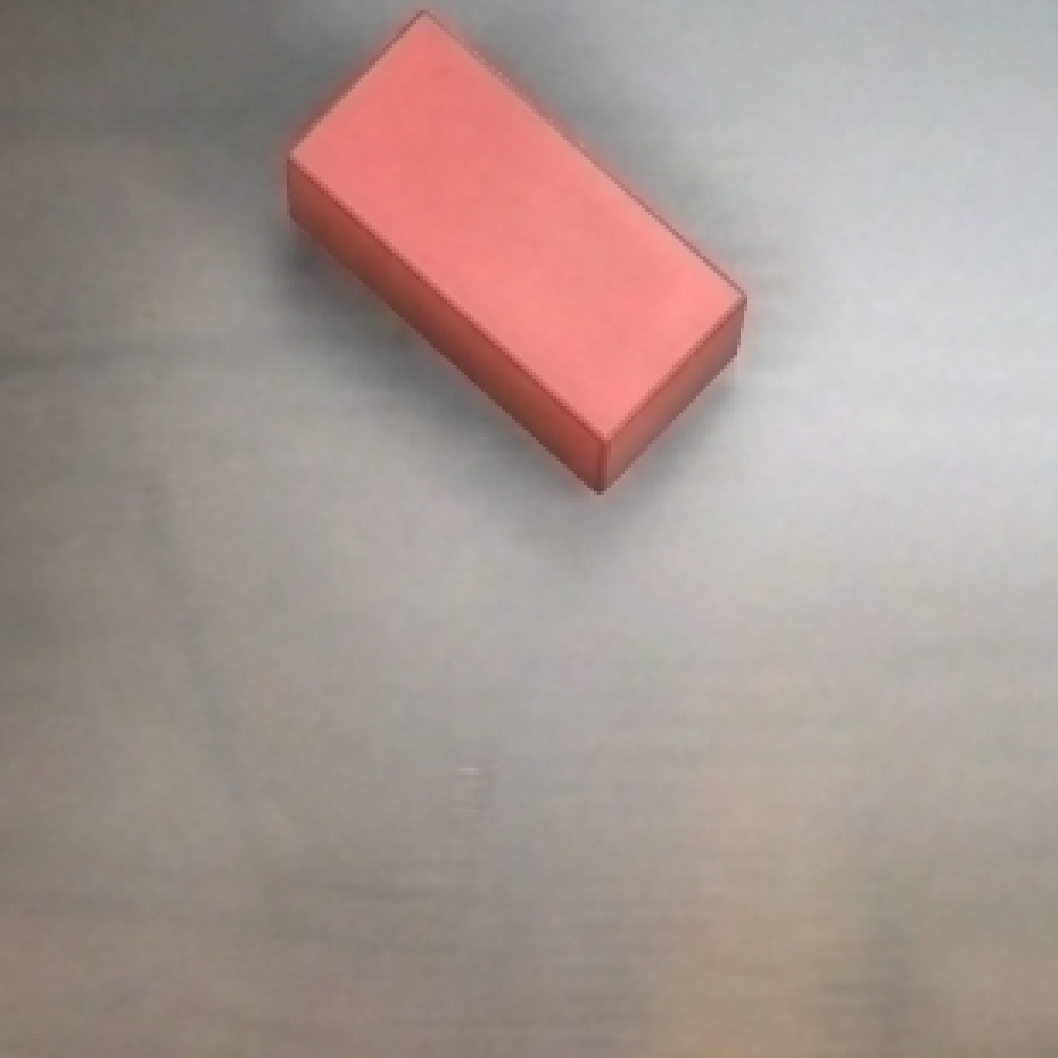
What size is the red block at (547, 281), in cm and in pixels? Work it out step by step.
True size ≈ 6.4 cm
Edges: (341, 95), (685, 406)
Apparent size = √((685 - 341)² + (406 - 95)²) = 464 px
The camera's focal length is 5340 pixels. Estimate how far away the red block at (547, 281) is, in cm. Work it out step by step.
Distance from the camera = focal length × true size / apparent size = 5340 × 6.4 / 464 = 73.7 cm
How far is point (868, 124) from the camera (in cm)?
75.6
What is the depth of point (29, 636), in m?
0.745
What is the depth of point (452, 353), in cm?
74.5
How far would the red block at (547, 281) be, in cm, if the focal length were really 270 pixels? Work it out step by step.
Distance from the camera = focal length × true size / apparent size = 270 × 6.4 / 464 = 3.7 cm
